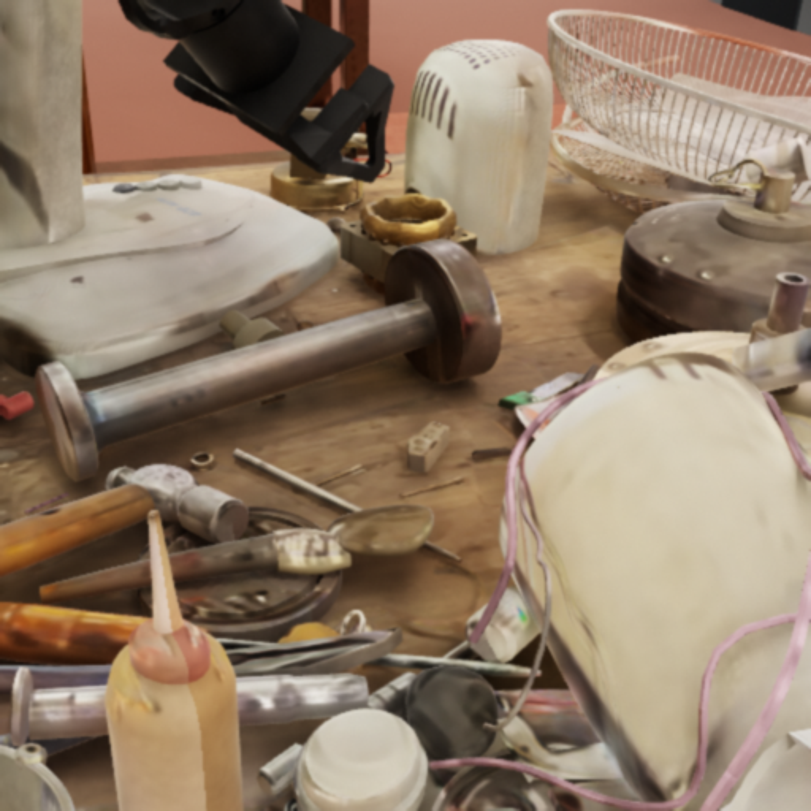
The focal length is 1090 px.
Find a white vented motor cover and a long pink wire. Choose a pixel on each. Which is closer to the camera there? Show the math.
White vented motor cover: at (483, 111), depth ≈ 77.1 cm
Long pink wire: at (767, 713), depth ≈ 26.3 cm
Comparison: 26.3 < 77.1
Closer: long pink wire
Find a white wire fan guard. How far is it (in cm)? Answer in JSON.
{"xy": [642, 119], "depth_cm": 97.0}
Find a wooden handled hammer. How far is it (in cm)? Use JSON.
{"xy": [213, 507], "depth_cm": 47.7}
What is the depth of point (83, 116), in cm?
164.5
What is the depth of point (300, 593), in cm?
46.7
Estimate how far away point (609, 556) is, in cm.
37.3
